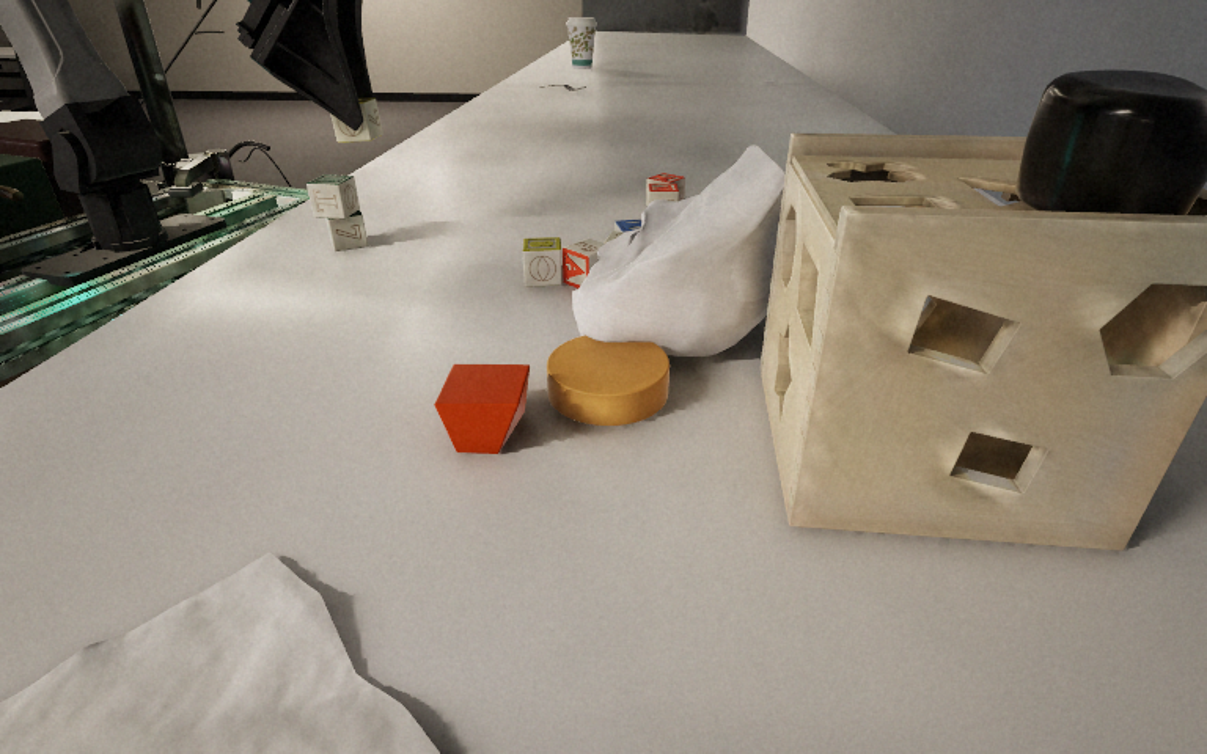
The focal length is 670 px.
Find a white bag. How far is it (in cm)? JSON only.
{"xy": [709, 278], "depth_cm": 37.6}
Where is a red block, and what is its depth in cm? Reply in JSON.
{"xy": [491, 402], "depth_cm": 32.5}
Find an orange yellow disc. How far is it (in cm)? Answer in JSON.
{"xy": [604, 373], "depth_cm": 37.0}
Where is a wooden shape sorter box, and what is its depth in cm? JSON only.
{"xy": [1036, 406], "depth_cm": 25.2}
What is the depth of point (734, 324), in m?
0.396
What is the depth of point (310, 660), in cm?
23.4
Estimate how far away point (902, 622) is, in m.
0.252
